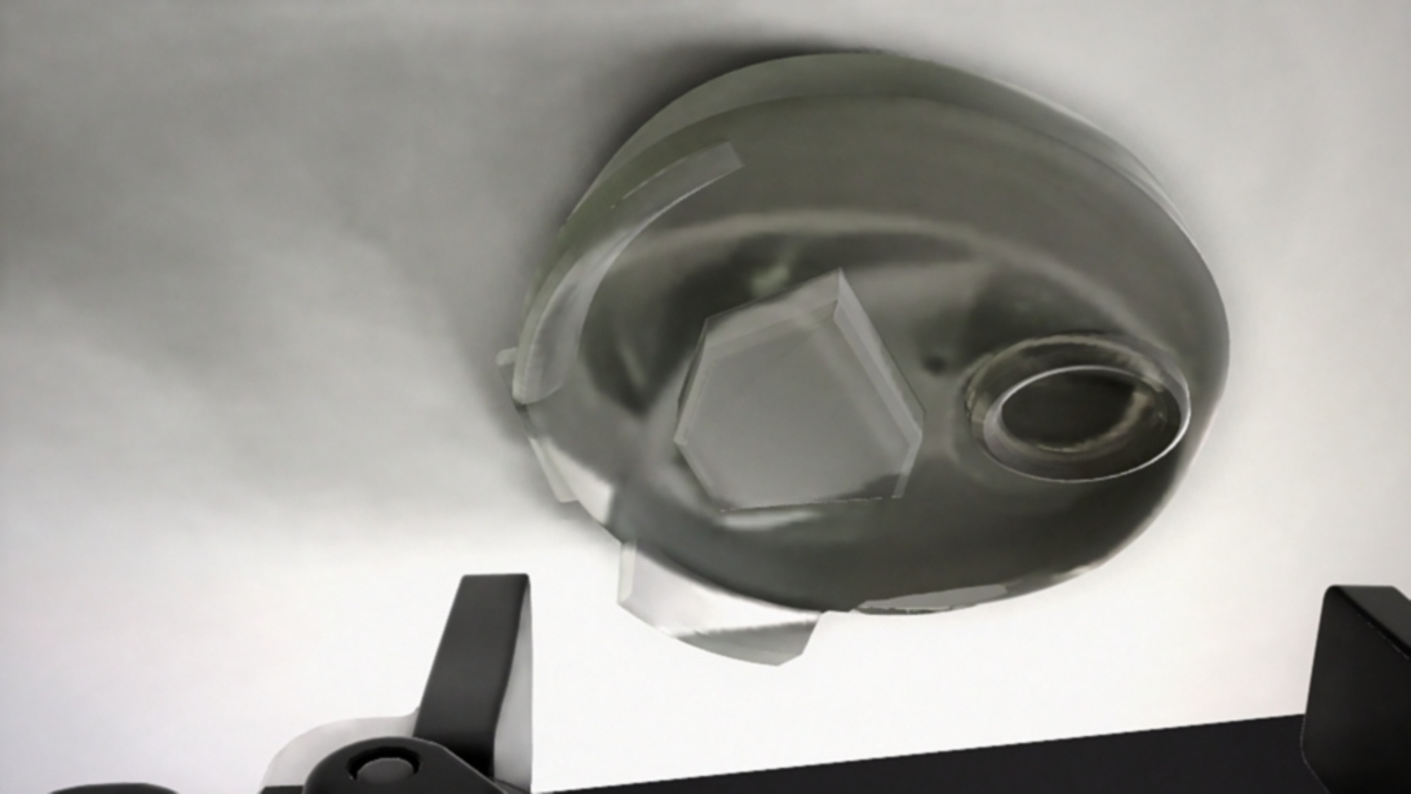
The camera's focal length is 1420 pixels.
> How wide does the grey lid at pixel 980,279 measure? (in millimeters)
87
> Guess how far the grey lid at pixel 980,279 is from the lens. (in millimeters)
172
